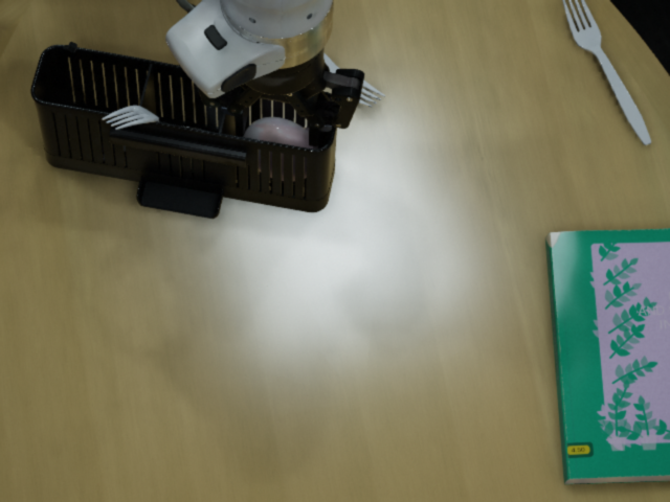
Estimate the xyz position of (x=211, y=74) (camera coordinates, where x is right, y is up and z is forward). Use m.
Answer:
(-0.095, 0.136, 1.822)

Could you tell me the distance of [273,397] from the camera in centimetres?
201.3

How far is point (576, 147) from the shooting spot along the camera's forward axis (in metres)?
2.123

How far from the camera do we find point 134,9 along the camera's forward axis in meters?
2.181

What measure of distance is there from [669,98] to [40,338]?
60.6cm

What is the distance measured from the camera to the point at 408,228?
2085 mm

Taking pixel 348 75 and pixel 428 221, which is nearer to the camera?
pixel 348 75

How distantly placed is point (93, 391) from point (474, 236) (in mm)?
360

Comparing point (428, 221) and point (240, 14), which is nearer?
point (240, 14)

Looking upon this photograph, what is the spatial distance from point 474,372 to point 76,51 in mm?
438

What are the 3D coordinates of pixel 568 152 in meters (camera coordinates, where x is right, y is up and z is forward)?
(0.209, 0.089, 2.121)

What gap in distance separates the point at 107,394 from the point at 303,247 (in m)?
0.217

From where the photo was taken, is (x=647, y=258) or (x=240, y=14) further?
(x=647, y=258)

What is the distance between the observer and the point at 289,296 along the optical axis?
6.742 feet

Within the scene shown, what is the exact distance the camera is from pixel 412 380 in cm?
202.1

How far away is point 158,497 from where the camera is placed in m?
1.972

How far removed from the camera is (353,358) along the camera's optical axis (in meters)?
2.030
